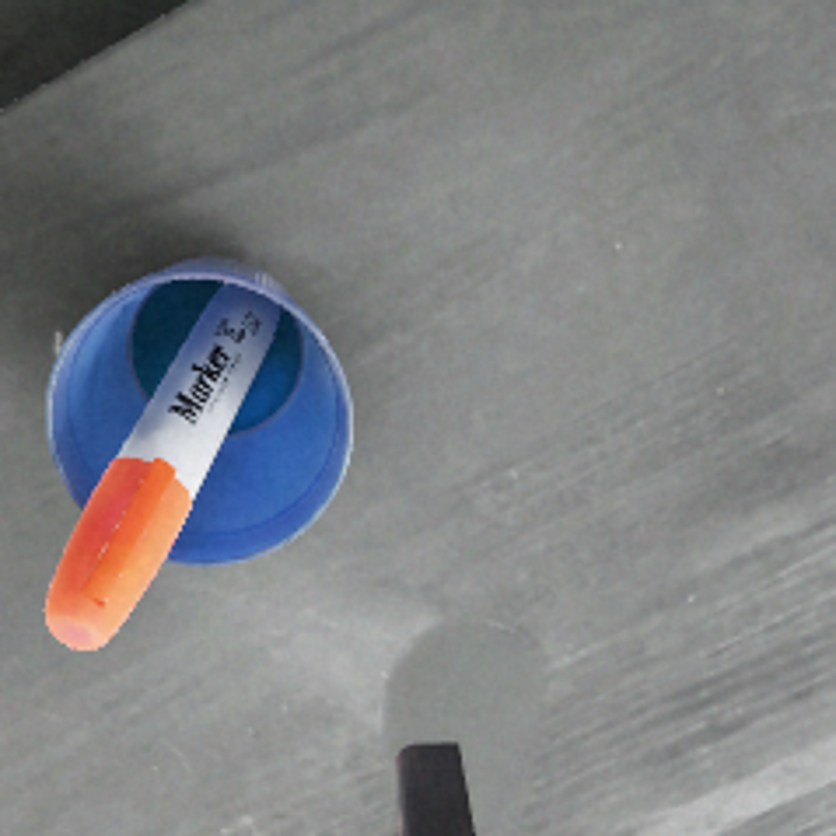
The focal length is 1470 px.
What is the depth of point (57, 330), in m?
0.431
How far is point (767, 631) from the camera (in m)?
0.495
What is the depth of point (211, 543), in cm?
38.6
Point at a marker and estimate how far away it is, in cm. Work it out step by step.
Pixel: (208, 355)
Edges: (172, 367), (240, 402)
Size in the image = sqrt((240 - 172)^2 + (402 - 367)^2) = 76 px
Physical size: about 2.0 cm
Distance from the camera = focal length * physical size / size in the image = 1470 * 2.0 / 76 = 38.7 cm
